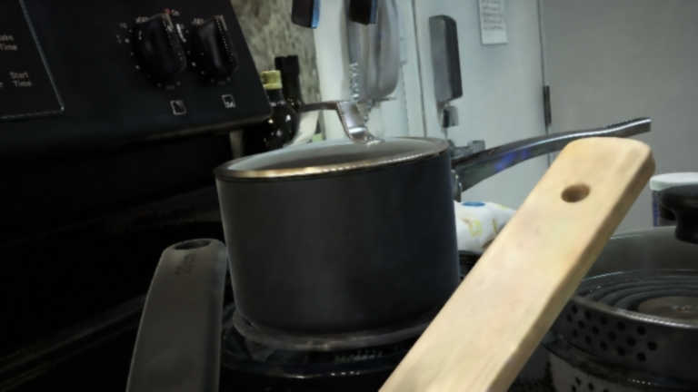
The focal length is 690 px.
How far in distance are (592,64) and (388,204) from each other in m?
1.965

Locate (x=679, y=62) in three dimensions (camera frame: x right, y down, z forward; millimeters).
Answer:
(998, -405, 2088)

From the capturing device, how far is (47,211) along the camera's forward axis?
0.575m

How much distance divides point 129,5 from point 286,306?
0.327 metres

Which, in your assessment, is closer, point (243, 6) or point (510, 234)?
point (510, 234)

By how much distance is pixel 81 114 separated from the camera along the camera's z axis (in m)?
0.536

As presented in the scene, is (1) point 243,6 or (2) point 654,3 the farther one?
(2) point 654,3

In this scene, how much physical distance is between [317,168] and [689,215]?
0.229 metres

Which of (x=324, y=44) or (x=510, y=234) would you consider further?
(x=324, y=44)

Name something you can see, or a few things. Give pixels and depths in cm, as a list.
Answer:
- wooden spoon (586,217): 16.9 cm
- stove knob (152,34): 60.6 cm
- dark grey pot (383,268): 45.1 cm
- dark grey cookware (191,332): 24.4 cm

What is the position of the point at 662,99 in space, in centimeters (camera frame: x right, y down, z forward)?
(96.6, -29.9, 213.2)

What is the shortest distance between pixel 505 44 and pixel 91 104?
57.88 inches

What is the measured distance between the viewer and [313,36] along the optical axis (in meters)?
1.019

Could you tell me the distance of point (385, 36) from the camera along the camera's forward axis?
1100 millimetres

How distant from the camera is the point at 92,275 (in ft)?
1.875

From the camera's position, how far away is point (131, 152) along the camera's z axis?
654 millimetres

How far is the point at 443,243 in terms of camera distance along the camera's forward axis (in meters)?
0.482

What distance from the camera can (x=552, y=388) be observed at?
0.380 meters
